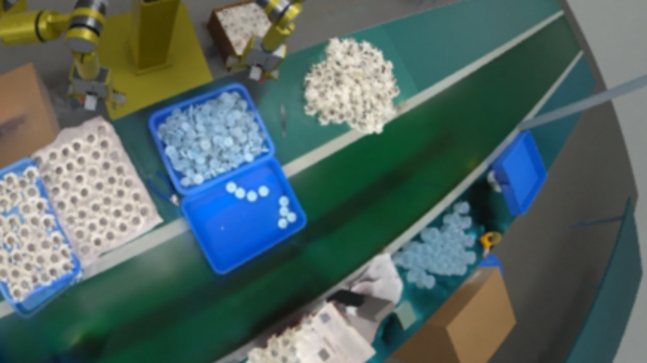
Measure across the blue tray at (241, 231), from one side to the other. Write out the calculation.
Actual size: about 24.7 cm
Edge pixels: (226, 178), (263, 252)
Size in pixels = sqrt((263 - 226)^2 + (252 - 178)^2) = 83 px
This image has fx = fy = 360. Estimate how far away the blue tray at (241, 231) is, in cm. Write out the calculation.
Distance = focal length * actual size / size in pixels = 360 * 24.7 / 83 = 107.1 cm
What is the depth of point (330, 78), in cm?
126.3
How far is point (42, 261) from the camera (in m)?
0.762
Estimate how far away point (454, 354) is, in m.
1.116
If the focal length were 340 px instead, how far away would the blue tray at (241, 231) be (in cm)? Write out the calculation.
Distance = focal length * actual size / size in pixels = 340 * 24.7 / 83 = 101.2 cm
